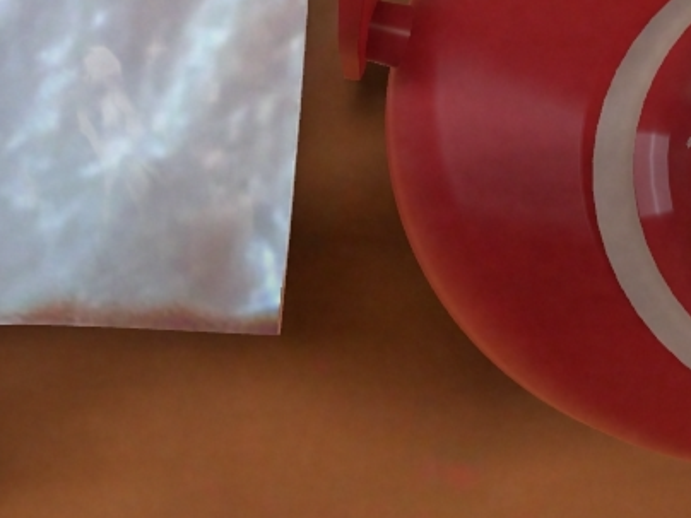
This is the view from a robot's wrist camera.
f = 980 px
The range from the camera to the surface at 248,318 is 19.7 cm.
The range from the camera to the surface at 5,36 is 19.6 cm.
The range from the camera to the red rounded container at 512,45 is 15.1 cm.
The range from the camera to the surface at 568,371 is 15.6 cm.
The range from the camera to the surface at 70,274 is 19.6 cm.
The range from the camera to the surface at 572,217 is 14.1 cm.
